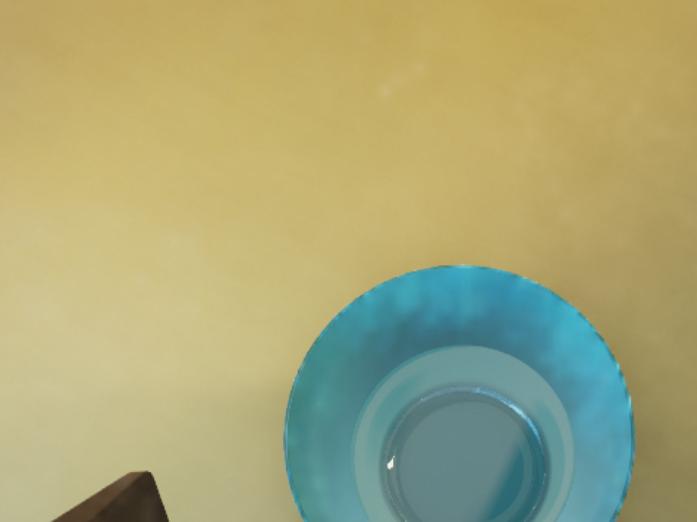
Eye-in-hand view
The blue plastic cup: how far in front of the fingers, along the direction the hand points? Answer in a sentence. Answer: In the gripper's forward direction, the gap from the tips to the blue plastic cup measures 8.9 cm.
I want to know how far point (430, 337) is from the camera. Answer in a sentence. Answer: The camera is separated from point (430, 337) by 21.8 cm.
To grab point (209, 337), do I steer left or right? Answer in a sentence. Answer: Horizontally, point (209, 337) is offset from the gripper to the left.
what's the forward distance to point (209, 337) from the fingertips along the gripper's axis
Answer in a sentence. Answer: The remaining forward travel before the fingers are even with point (209, 337) is 14.2 cm.
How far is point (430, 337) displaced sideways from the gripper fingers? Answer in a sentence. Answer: The off-center distance of point (430, 337) from the gripper centerline is 0.9 cm to the left.
